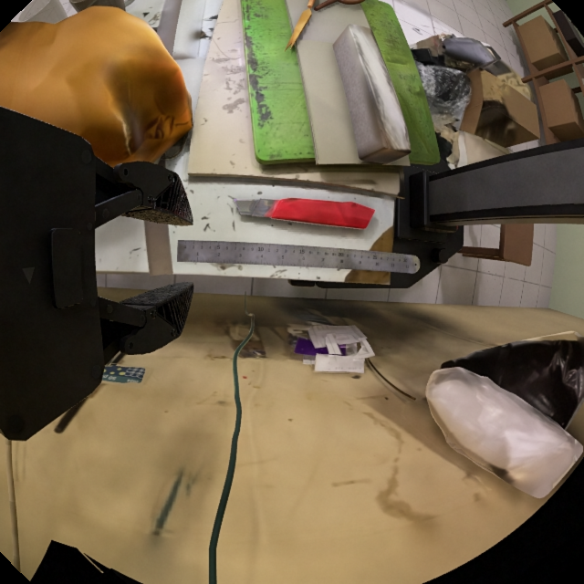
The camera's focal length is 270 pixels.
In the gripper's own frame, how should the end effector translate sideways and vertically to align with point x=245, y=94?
The in-plane displacement from the gripper axis to point x=245, y=94 amounts to 1.4 cm to the right and 20.1 cm up.

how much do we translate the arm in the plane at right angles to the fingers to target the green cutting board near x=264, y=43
For the TCP to aim directly at the green cutting board near x=264, y=43, the required in-plane correction is 3.6 cm to the right and 28.3 cm up.

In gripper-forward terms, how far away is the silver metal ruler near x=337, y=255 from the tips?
Along the tool axis, the silver metal ruler near x=337, y=255 sits beyond the tool tip by 14.9 cm.

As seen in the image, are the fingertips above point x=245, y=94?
No.

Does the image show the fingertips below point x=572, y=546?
No.

